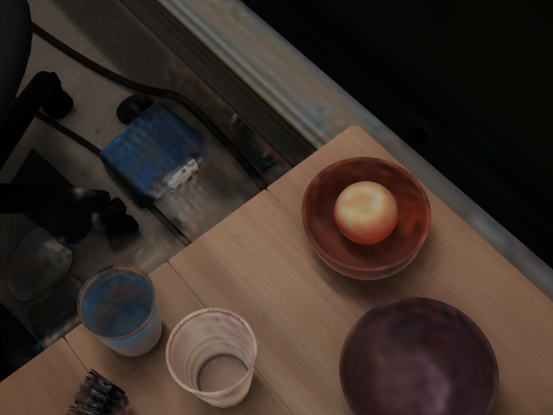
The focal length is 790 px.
Give the depth of the grey rounded blob at pixel <33, 253> relative to the camera. In centimetres, please. Answer in JSON. Answer: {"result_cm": 143.9}
Give the depth of the round fruit at pixel <362, 221> relative to the camera. In centimetres, please. Answer in JSON. Answer: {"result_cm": 86.2}
Give the depth of the dark brush at pixel <98, 400> relative to the camera. In centimetres, please. Answer in JSON. Answer: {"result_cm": 81.2}
Give the depth of the blue cup at pixel <111, 313> relative to the camera. In centimetres, please. Answer in JSON. Answer: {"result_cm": 88.8}
